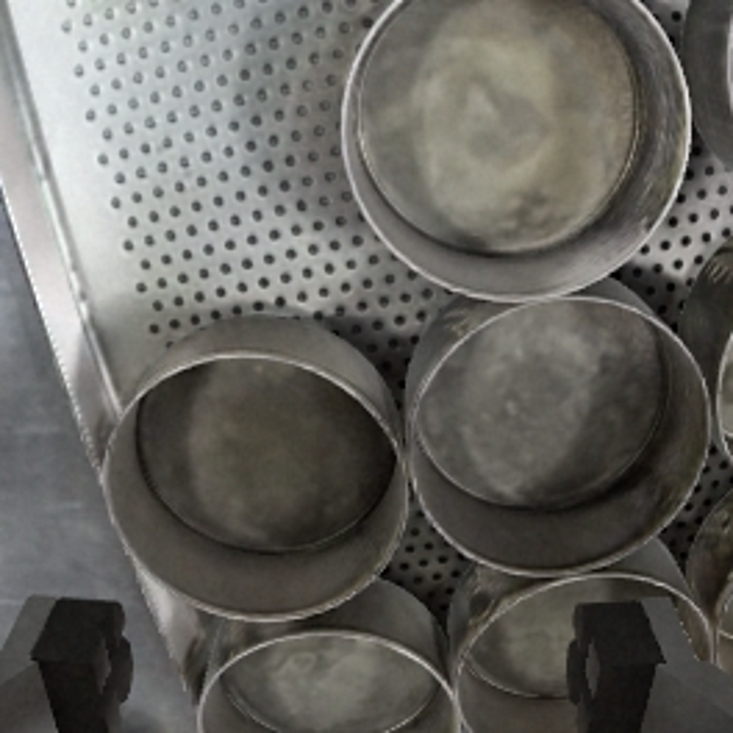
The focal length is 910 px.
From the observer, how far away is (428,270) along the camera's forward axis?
17.0 centimetres

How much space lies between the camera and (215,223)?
0.630 feet

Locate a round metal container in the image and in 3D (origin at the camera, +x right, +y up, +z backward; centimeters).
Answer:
(548, 187), at (3.9, 3.8, -18.8)

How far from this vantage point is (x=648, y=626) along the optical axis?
0.125 meters

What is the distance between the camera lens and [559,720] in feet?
0.766

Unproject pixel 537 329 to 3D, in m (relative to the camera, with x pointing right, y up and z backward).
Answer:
(0.038, 0.008, -0.200)

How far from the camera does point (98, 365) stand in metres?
0.203

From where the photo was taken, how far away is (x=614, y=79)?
17.9 centimetres

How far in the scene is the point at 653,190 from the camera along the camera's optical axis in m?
0.171

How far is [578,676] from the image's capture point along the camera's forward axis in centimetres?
13.2

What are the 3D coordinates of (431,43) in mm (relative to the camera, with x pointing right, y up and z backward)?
(13, 66, -176)
